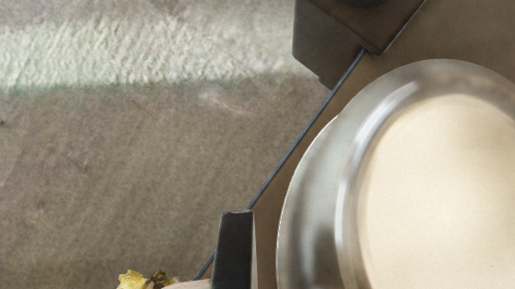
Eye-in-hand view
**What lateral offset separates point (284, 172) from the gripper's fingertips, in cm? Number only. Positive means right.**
-3.2

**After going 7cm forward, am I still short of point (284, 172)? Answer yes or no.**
no

